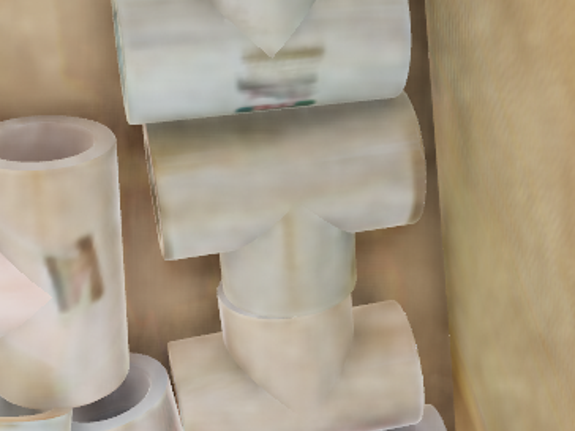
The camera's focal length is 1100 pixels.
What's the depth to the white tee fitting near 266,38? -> 23 cm
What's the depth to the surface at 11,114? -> 26 cm
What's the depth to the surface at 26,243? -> 24 cm
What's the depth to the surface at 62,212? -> 24 cm
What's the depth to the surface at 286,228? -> 25 cm
